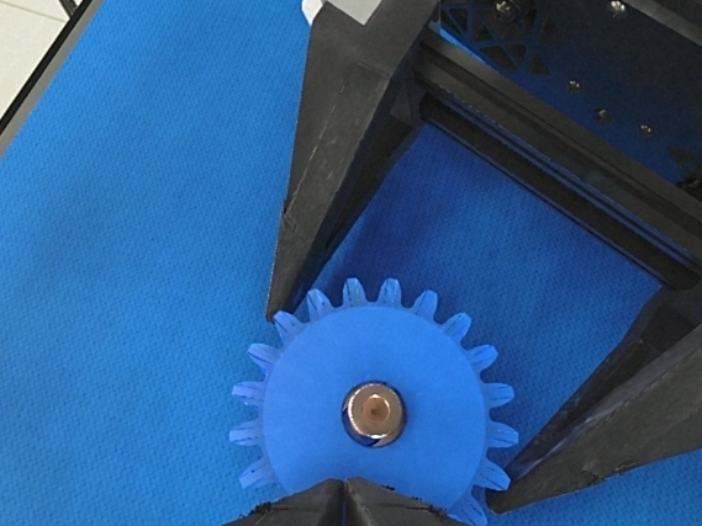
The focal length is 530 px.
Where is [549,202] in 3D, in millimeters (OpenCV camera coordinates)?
(57, -17, 156)

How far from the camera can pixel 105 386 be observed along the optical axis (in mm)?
166

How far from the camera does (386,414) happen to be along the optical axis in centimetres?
11.7

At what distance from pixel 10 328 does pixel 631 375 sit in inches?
7.33

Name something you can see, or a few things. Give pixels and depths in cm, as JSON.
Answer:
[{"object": "metal shaft", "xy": [375, 409], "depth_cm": 12.2}]

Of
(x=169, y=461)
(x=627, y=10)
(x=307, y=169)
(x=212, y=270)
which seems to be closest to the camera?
(x=627, y=10)

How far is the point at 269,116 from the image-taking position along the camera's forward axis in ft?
0.661

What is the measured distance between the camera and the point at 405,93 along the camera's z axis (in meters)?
0.139

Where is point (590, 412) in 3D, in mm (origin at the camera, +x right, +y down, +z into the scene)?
(57, 36, 130)

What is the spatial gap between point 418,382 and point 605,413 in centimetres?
4.2

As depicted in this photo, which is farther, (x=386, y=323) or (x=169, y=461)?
(x=169, y=461)

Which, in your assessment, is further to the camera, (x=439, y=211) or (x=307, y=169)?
(x=439, y=211)

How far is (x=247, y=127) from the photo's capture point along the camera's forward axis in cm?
19.9

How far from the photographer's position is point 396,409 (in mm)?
117

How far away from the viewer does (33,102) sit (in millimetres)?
201

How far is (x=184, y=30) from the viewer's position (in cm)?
21.4

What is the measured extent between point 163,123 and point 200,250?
0.054 m

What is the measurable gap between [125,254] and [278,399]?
9.1 cm
